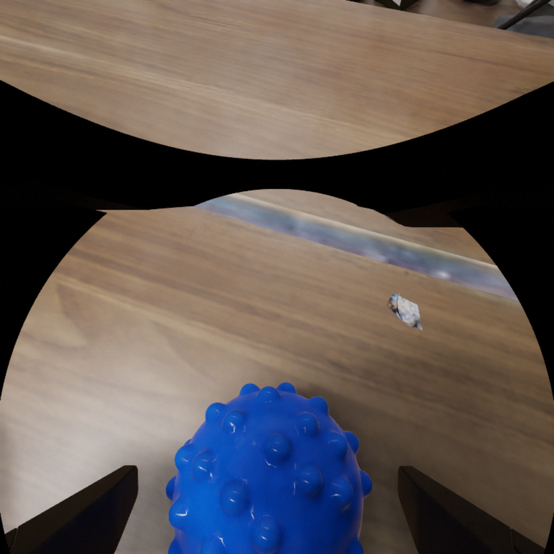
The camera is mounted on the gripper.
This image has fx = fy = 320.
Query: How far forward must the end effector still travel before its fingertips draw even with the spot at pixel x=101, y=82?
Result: The spot at pixel x=101, y=82: 15.2 cm.
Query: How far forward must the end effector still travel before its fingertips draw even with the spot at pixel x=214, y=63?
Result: The spot at pixel x=214, y=63: 16.5 cm.
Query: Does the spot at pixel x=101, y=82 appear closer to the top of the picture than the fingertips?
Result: Yes.
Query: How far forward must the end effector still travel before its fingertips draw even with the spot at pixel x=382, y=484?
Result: The spot at pixel x=382, y=484: 2.3 cm.
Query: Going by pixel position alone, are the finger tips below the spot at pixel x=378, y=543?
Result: No.
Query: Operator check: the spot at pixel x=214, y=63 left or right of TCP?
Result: Left, that's it.
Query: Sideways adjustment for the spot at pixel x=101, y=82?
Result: Approximately 13.2 cm to the left.
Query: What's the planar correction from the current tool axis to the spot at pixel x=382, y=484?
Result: You'd move 4.5 cm to the right and 1.7 cm down.
